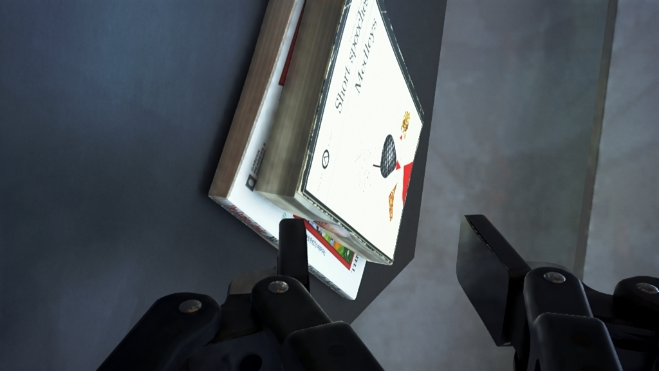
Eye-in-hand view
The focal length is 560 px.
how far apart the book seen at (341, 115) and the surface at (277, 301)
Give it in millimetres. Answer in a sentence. distance from the book seen at (341, 115) to the surface at (277, 301) is roughly 126 millimetres
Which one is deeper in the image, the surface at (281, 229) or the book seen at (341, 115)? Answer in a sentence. Between the book seen at (341, 115) and the surface at (281, 229), the more distant from the lens is the book seen at (341, 115).
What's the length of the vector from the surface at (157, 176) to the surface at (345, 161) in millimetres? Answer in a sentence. Between the surface at (157, 176) and the surface at (345, 161), the distance is 95 millimetres.
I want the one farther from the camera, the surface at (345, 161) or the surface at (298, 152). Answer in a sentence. Comparing the surface at (345, 161) with the surface at (298, 152), the object at greater depth is the surface at (345, 161).
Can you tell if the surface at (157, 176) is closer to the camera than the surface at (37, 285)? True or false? False.
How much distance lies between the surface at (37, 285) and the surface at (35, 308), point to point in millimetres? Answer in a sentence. The segment joining the surface at (37, 285) and the surface at (35, 308) has a length of 5 millimetres.
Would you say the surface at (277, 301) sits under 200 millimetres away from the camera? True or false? True.
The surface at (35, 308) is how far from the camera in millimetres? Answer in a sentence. In camera coordinates, the surface at (35, 308) has a depth of 132 millimetres.
